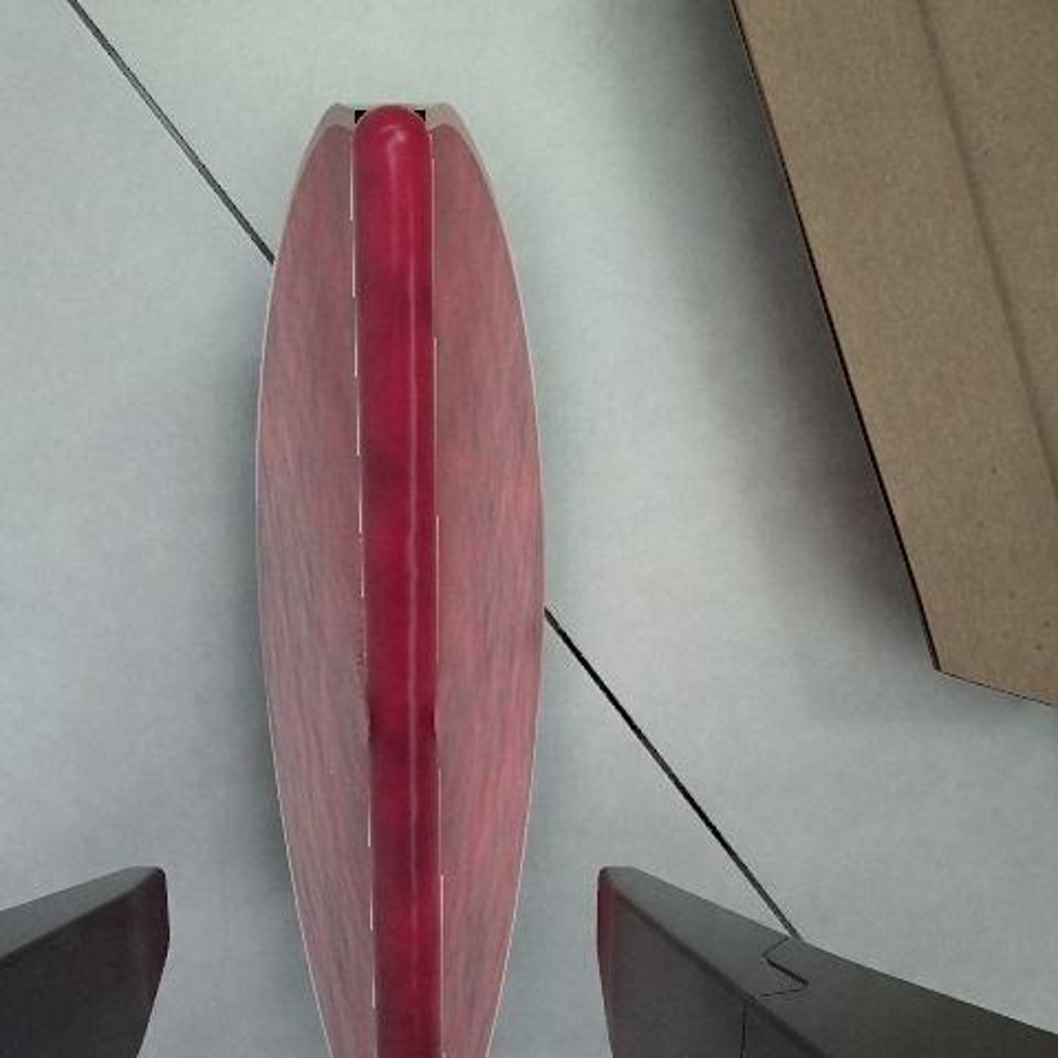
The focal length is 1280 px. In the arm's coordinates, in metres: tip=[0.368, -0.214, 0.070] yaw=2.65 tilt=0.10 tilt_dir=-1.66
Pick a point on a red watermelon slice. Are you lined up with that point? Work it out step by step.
Red watermelon slice: pixel (366, 761)
Spot straight below the gripper: (389, 863)
Offset right in the picture ~ -0.003 m
Offset up in the picture ~ 0.012 m
Picture right, in the arm's axes = (cos(yaw), sin(yaw)) = (cos(2.65), sin(2.65)) = (-0.882, 0.472)
Picture up, in the arm's axes = (-sin(yaw), cos(yaw)) = (-0.472, -0.882)
Move = offset right * picture right + offset up * picture up = -0.003 * (-0.882, 0.472) + 0.012 * (-0.472, -0.882) = (-0.003, -0.012) m
New position = tip + move = (0.368, -0.214) + (-0.003, -0.012) = (0.365, -0.226) m
Distance to move = sqrt((-0.003)**2 + (-0.012)**2) = 0.012 m
Lined up (within 0.02 m)? 0.012 < 0.02, so yes
